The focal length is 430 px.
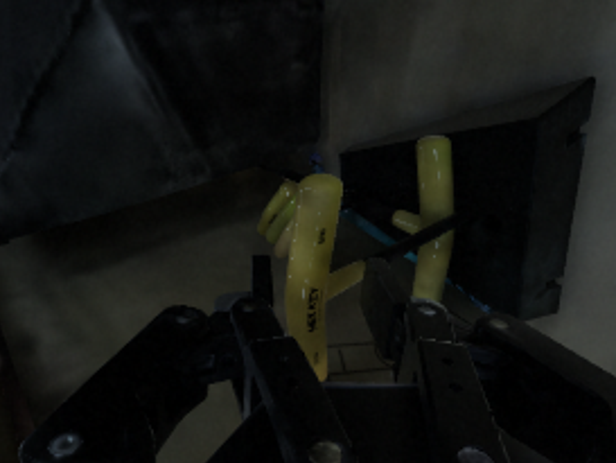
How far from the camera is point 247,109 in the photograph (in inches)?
15.49

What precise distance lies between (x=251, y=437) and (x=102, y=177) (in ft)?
0.971

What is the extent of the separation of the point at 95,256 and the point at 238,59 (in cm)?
21.0

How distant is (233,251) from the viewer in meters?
0.392

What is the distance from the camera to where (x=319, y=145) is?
18.17 inches

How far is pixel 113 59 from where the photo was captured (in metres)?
0.297

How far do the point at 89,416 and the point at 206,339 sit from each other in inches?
1.59

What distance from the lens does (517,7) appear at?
11.41 inches

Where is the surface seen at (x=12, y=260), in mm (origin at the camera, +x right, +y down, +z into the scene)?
(-267, 27, 350)

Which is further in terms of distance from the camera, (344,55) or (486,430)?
(344,55)

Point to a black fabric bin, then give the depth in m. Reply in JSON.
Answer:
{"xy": [102, 82], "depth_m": 0.295}

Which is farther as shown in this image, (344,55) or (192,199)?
(192,199)

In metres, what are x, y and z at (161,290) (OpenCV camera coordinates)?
(-0.125, 0.050, 0.338)

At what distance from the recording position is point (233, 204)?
465 mm

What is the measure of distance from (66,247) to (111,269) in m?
0.061

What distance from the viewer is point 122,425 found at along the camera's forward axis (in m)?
0.076

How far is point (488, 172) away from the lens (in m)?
0.285
